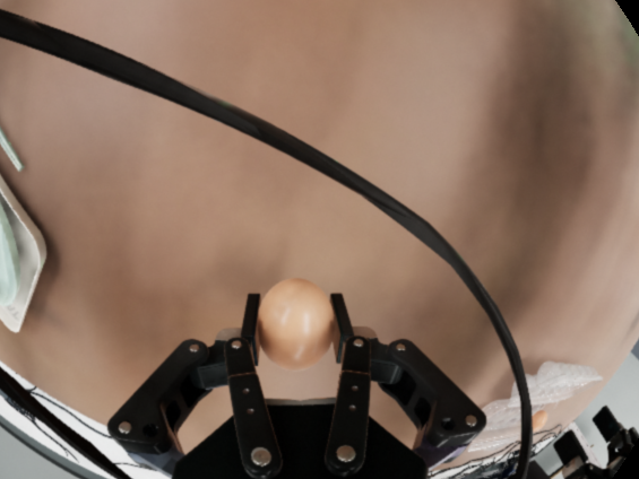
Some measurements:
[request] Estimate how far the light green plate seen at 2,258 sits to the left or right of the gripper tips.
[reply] 36.8 centimeters to the left
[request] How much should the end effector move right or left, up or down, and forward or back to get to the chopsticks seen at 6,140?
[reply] 30.2 centimeters to the left, then 13.1 centimeters up, then 6.3 centimeters forward
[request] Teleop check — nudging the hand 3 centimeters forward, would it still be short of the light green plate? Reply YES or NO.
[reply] YES
